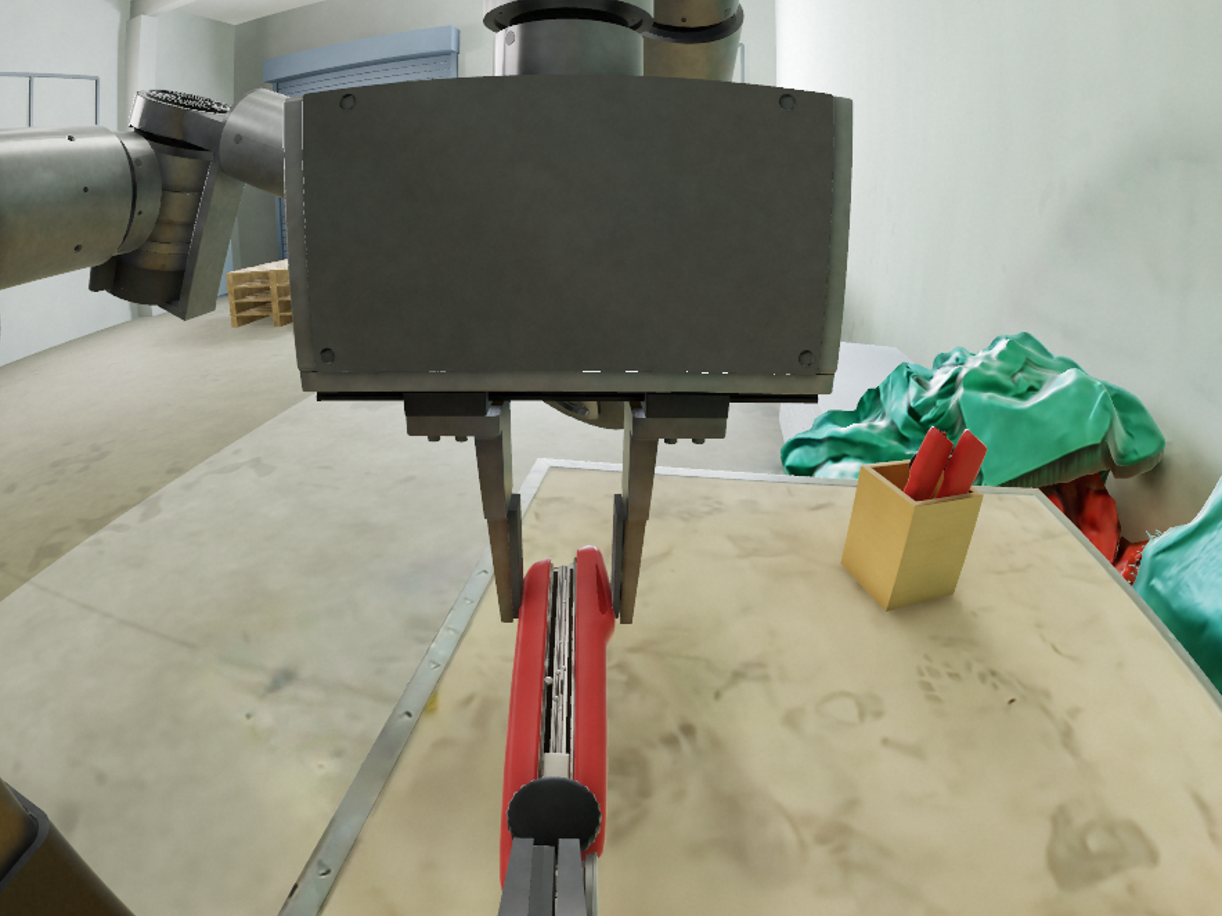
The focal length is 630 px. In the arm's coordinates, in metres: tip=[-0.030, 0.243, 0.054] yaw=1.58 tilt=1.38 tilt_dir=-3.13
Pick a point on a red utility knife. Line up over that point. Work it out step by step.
Red utility knife: pixel (925, 479)
Spot straight below the gripper: (549, 900)
Error right in the picture ≈ 0.278 m
Error up in the picture ≈ 0.326 m
Picture right, in the arm's axes = (cos(yaw), sin(yaw)) = (cos(1.58), sin(1.58)) = (-0.009, 1.000)
Picture up, in the arm's axes = (-sin(yaw), cos(yaw)) = (-1.000, -0.009)
Move = error right · picture right + error up · picture up = 0.278 · (-0.009, 1.000) + 0.326 · (-1.000, -0.009) = (-0.329, 0.275) m
Target = tip + move = (-0.030, 0.243) + (-0.329, 0.275) = (-0.359, 0.518) m
Length of the move = √((-0.329)² + 0.275²) = 0.429 m
Lined up already (within 0.02 m)? 0.429 ≥ 0.02, so no
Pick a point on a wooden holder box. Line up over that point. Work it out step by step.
Wooden holder box: pixel (914, 545)
Spot straight below the gripper: (549, 900)
Error right in the picture ≈ 0.273 m
Error up in the picture ≈ 0.312 m
Picture right, in the arm's axes = (cos(yaw), sin(yaw)) = (cos(1.58), sin(1.58)) = (-0.009, 1.000)
Picture up, in the arm's axes = (-sin(yaw), cos(yaw)) = (-1.000, -0.009)
Move = error right · picture right + error up · picture up = 0.273 · (-0.009, 1.000) + 0.312 · (-1.000, -0.009) = (-0.314, 0.270) m
Target = tip + move = (-0.030, 0.243) + (-0.314, 0.270) = (-0.344, 0.513) m
Length of the move = √((-0.314)² + 0.270²) = 0.414 m
Lined up already (within 0.02 m)? 0.414 ≥ 0.02, so no
